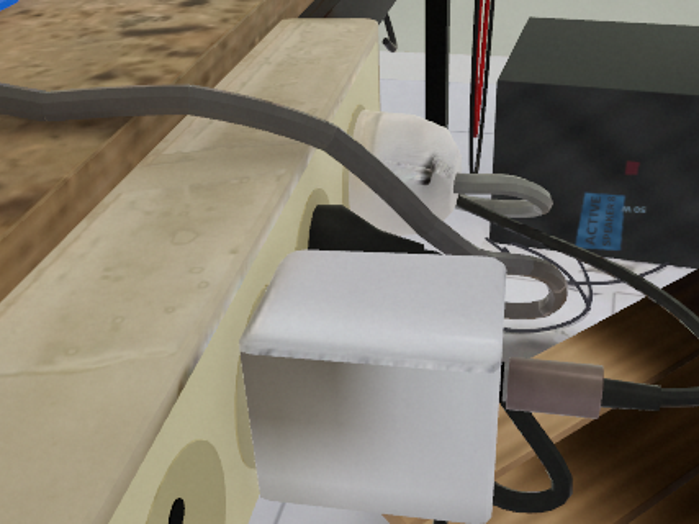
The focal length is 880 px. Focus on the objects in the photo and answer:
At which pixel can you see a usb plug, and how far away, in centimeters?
(545,379), 15.5 centimeters

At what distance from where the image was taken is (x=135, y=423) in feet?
0.387

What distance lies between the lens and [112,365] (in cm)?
12.9

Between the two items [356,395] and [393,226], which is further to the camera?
[393,226]

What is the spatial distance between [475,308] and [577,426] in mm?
432

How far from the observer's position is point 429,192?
223 millimetres

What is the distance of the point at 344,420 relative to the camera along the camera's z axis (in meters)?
0.151

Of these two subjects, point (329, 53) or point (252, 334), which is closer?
point (252, 334)

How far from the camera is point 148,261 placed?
0.152m

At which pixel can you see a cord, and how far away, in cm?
(696, 395), 15.5 cm

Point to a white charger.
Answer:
[347,364]

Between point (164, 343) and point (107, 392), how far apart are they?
0.041ft

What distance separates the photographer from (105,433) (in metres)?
0.117

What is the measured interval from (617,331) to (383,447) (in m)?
0.513

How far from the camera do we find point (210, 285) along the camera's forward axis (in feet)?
0.476

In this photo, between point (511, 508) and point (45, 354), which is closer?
point (45, 354)

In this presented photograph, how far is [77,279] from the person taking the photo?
149 mm

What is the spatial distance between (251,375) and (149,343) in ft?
0.075

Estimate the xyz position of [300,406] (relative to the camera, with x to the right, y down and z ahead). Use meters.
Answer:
(-0.008, 0.025, 0.151)

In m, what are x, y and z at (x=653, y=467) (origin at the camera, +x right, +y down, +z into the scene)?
(0.180, 0.121, 0.520)
